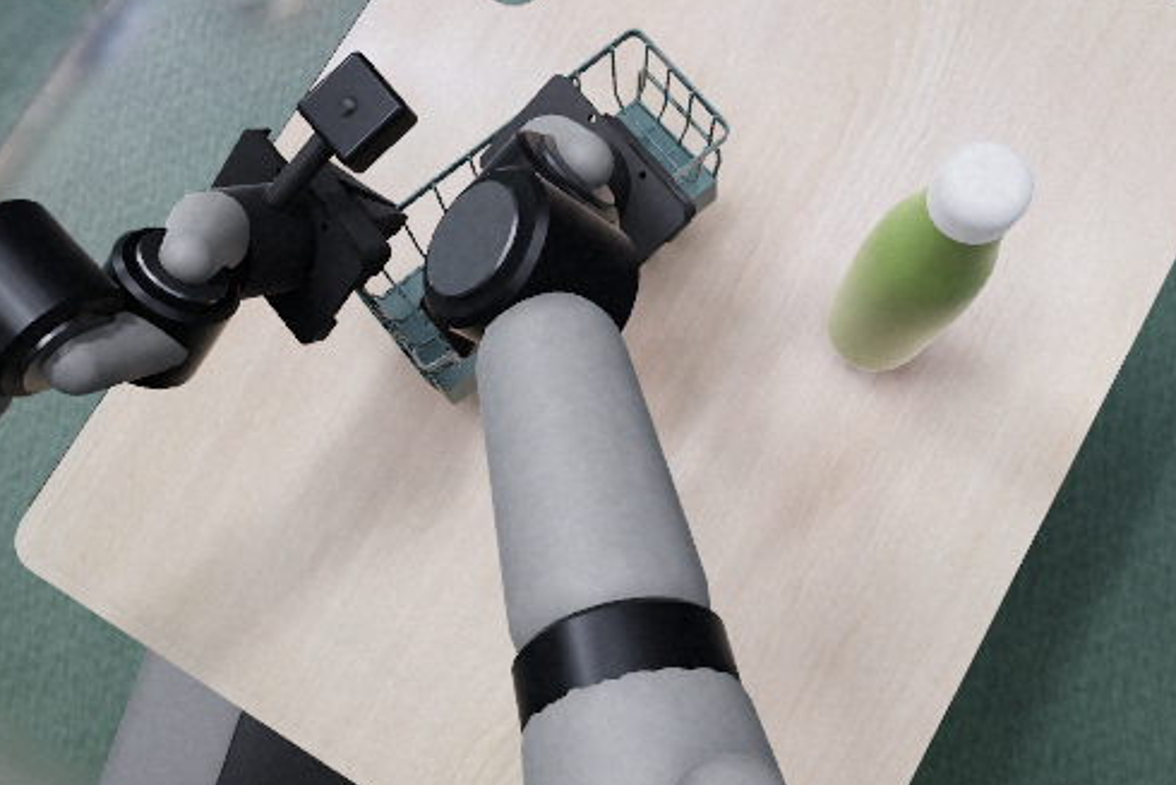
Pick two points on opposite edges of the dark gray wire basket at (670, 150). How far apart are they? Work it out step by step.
Actual span ≈ 11.0 cm
Opposite edges: (602, 50), (717, 171)
Apparent span = √((717 − 602)² + (171 − 50)²) = 167 px
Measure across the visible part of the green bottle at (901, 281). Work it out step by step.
Actual span ≈ 6.7 cm
Opposite edges: (857, 249), (954, 321)
Apparent span = √((954 − 857)² + (321 − 249)²) = 121 px
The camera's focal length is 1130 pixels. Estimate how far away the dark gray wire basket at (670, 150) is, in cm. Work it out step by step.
Depth = focal length × actual span / apparent span = 1130 × 11.0 / 167 = 74.4 cm
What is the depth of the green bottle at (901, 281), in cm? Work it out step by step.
Depth = focal length × actual span / apparent span = 1130 × 6.7 / 121 = 62.6 cm
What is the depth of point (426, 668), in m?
0.747
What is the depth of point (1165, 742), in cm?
134.1
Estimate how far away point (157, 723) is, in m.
1.225
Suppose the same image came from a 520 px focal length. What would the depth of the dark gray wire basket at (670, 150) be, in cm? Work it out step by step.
Depth = focal length × actual span / apparent span = 520 × 11.0 / 167 = 34.3 cm
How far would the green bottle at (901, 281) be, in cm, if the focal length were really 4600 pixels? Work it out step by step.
Depth = focal length × actual span / apparent span = 4600 × 6.7 / 121 = 254.7 cm
